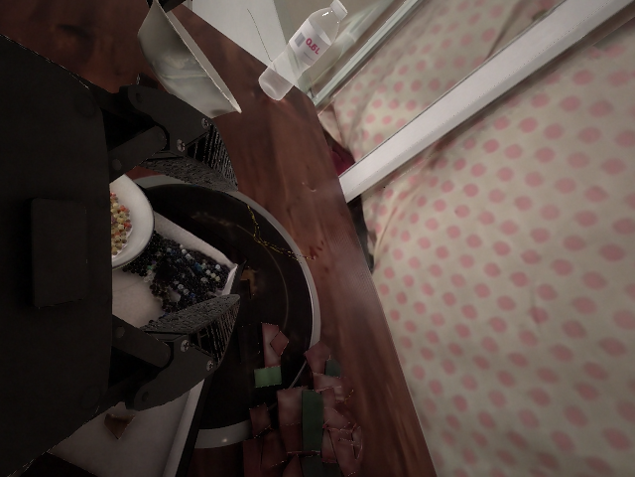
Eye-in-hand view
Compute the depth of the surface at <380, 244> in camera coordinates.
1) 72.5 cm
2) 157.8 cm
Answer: 1
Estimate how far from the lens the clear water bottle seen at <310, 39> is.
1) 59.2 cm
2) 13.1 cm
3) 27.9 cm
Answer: 1
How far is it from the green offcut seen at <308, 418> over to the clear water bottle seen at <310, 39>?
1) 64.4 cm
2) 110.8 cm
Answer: 1
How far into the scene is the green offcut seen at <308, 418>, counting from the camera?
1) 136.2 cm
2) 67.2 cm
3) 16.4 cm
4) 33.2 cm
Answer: 4
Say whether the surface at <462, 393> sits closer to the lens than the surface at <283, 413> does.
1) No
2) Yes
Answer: 1
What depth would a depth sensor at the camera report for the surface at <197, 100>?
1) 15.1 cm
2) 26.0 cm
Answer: 2
